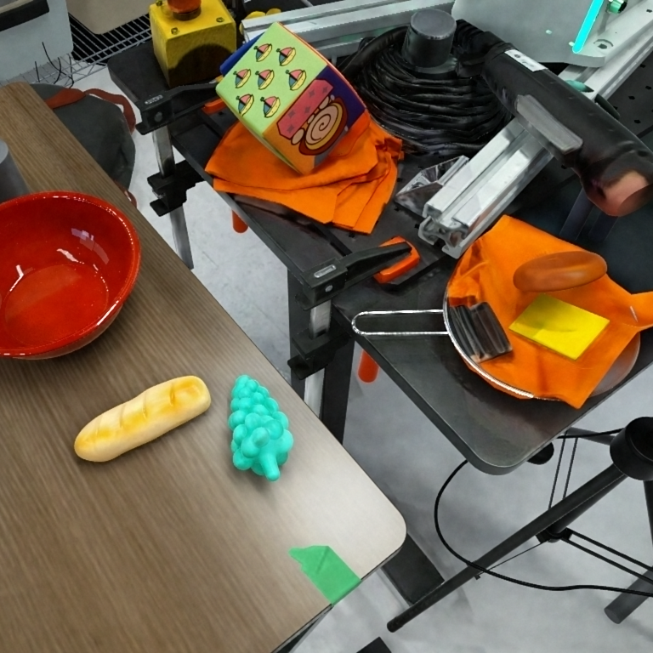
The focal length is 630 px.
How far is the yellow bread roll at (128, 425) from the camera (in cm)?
42.7
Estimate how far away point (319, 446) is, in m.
0.444
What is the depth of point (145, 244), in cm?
55.9
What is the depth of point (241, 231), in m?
0.795
